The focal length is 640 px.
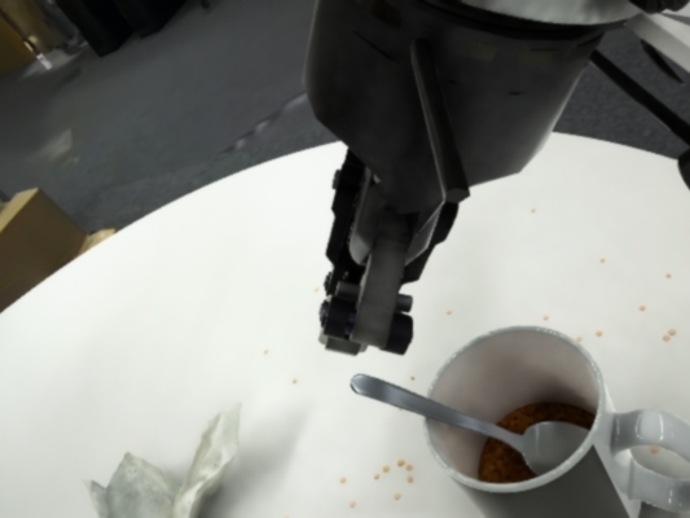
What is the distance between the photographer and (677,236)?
1.451ft

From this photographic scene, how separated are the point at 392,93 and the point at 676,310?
1.085 ft

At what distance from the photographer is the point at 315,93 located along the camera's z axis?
0.175 m

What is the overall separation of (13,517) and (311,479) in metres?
0.311

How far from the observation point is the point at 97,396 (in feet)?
2.131

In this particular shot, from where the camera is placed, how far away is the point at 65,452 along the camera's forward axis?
613 millimetres

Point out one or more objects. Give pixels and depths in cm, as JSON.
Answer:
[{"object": "silver spoon", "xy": [554, 438], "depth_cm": 33.5}]

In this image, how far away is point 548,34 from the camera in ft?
0.465

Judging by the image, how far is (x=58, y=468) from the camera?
60.2cm

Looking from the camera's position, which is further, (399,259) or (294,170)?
(294,170)

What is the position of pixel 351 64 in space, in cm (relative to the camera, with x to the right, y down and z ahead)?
(0.2, -4.8, 15.7)

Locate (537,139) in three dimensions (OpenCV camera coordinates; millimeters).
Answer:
(52, -32, 170)

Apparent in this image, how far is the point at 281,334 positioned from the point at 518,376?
0.271 metres

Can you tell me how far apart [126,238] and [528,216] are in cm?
56.0

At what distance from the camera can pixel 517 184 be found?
1.843 ft

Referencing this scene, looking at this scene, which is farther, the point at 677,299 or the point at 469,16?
the point at 677,299

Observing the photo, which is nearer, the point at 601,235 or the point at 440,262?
the point at 601,235

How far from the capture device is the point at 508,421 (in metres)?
0.368
